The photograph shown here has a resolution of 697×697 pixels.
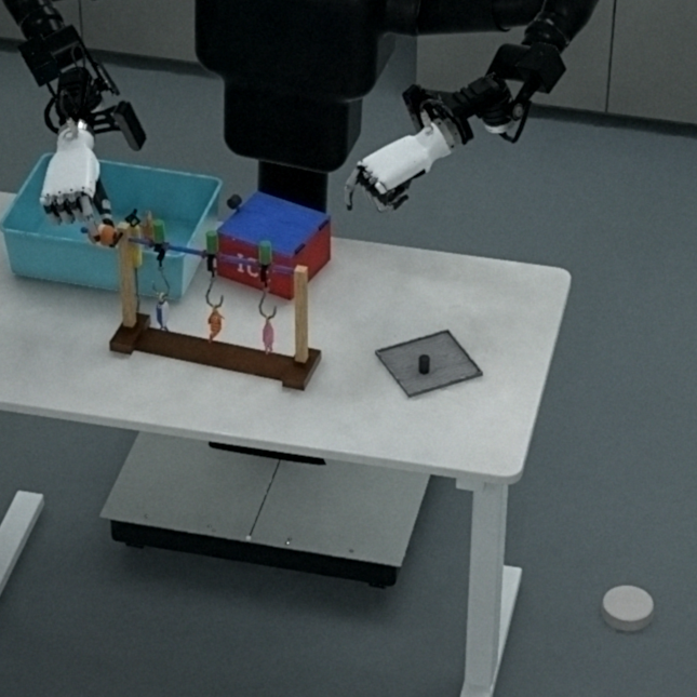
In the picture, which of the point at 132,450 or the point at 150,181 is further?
the point at 132,450

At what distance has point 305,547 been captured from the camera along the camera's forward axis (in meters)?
4.402

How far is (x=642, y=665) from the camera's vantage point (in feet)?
14.188

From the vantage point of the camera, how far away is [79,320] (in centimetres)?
390.6

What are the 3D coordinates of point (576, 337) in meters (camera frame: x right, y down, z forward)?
(0.470, -0.022, 5.056)

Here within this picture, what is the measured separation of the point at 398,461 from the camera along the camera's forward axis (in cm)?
364.5

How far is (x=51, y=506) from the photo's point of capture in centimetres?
464.9

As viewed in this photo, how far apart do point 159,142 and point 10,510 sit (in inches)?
51.47

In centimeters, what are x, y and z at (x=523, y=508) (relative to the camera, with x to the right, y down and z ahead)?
(33.1, 30.2, 464.6)

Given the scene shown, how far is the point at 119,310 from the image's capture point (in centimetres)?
392.6

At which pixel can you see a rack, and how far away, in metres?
[141, 340], 3.858 metres

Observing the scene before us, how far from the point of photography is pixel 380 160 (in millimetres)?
3749

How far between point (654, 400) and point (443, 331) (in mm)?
1130

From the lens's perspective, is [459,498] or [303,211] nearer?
[303,211]

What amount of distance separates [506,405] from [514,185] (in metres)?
1.808

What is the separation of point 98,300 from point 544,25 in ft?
2.736

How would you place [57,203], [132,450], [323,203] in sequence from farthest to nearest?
1. [132,450]
2. [323,203]
3. [57,203]

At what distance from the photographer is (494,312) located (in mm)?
3925

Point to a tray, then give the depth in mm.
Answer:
(429, 373), 3799 mm
